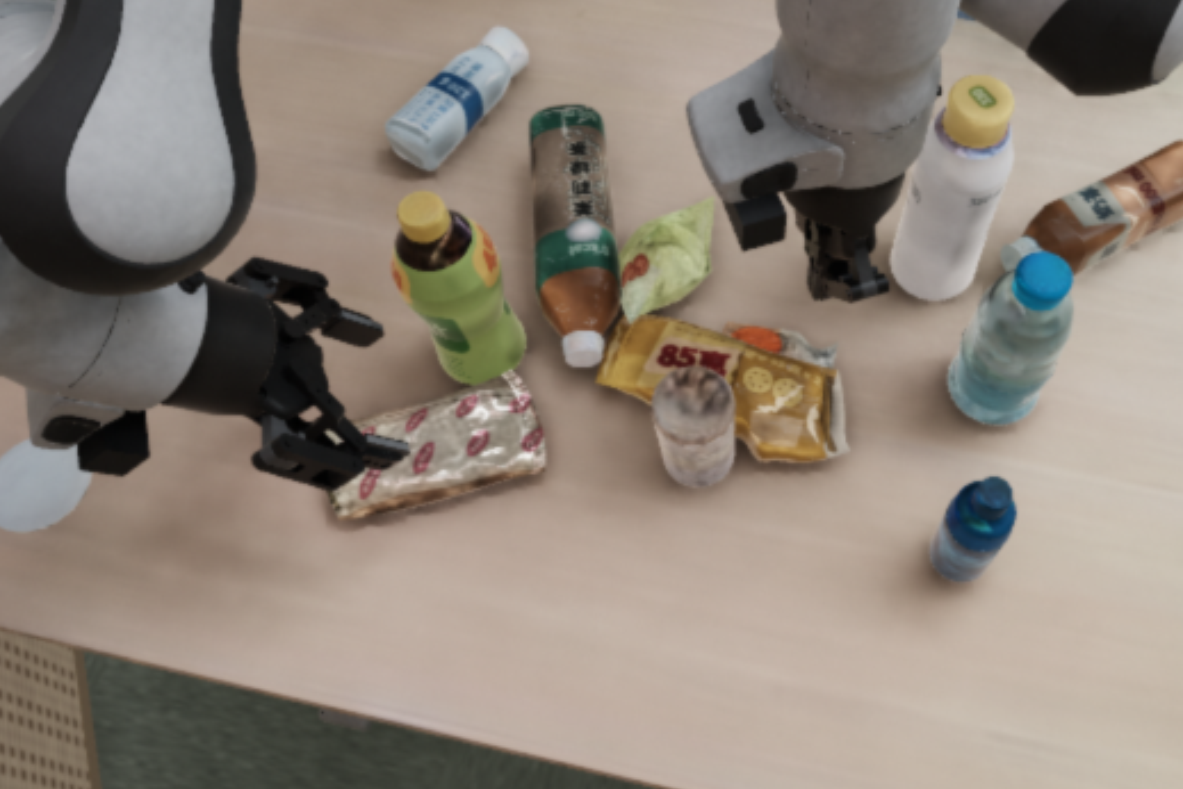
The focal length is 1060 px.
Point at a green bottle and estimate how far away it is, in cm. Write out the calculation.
Pixel: (450, 297)
Endpoints: (417, 314), (501, 282)
Size in pixels = sqrt((501 - 417)**2 + (314 - 282)**2) = 90 px
Actual size ~ 5.9 cm
Depth = focal length * actual size / size in pixels = 1060 * 5.9 / 90 = 69.5 cm
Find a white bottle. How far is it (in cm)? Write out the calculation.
Pixel: (953, 231)
Endpoints: (907, 189), (991, 219)
Size in pixels = sqrt((991 - 907)**2 + (219 - 189)**2) = 89 px
Actual size ~ 6.3 cm
Depth = focal length * actual size / size in pixels = 1060 * 6.3 / 89 = 75.0 cm
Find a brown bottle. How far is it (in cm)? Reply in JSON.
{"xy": [1120, 208], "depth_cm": 81.5}
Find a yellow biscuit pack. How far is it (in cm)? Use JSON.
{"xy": [801, 432], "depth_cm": 75.1}
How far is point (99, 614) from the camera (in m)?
0.728
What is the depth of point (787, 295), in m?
0.842
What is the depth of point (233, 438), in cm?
78.8
